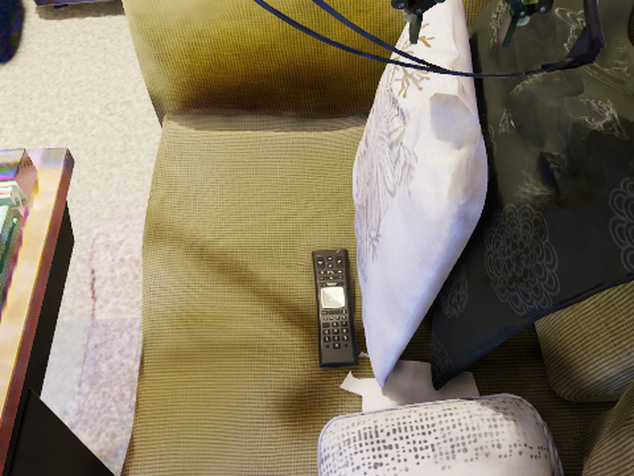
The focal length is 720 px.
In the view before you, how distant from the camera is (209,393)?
0.988m

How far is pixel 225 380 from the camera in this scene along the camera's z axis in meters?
1.000

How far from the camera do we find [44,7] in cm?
217.8

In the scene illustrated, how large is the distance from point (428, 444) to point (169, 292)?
46.7 centimetres

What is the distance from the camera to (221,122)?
1.294m

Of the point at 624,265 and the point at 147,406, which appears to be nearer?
the point at 624,265

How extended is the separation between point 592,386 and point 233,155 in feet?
2.209

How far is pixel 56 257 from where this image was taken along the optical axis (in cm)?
85.1

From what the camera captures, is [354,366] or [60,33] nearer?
[354,366]

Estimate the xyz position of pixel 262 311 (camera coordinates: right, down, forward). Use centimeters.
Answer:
(-8.1, 10.9, 107.0)

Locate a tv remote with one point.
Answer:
(338,337)

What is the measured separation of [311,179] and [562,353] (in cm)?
48.8

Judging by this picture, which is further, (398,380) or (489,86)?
(398,380)

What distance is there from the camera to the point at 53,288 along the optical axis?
2.754 ft

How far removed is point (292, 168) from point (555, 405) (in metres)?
0.556

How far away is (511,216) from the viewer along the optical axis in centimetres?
81.5

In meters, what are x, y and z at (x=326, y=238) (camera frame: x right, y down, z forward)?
(0.016, 0.001, 1.144)

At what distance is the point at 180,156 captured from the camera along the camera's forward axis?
1238 mm

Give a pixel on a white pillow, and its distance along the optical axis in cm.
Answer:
(414, 127), 78.2 cm
